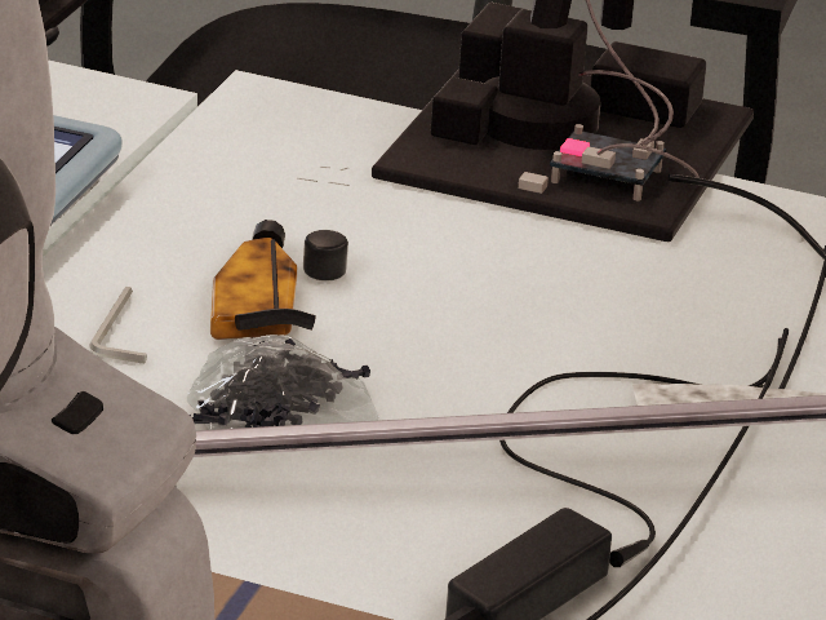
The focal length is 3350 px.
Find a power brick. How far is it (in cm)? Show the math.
Pixel: (529, 562)
Opposite edges: (517, 536), (562, 605)
Span in pixels = √((562 − 517)² + (605 − 536)²) = 82 px
Actual span ≈ 4.4 cm
Depth = focal length × actual span ÷ span in pixels = 3350 × 4.4 ÷ 82 = 179.8 cm
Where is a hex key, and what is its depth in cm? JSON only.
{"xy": [125, 295], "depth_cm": 207.0}
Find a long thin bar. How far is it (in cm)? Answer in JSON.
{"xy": [498, 429], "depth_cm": 189.4}
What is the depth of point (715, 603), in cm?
180.8
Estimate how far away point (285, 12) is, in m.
3.081
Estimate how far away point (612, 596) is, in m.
1.810
